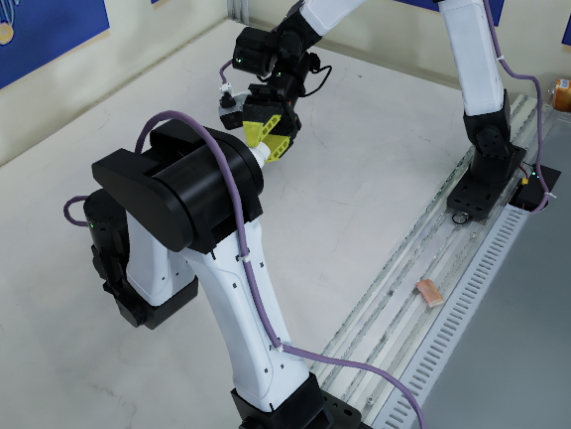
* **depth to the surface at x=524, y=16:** 119.2 centimetres
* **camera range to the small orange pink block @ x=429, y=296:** 89.5 centimetres
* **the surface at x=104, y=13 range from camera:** 123.4 centimetres
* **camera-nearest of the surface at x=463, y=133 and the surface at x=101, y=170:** the surface at x=101, y=170
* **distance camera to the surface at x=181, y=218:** 46.6 centimetres
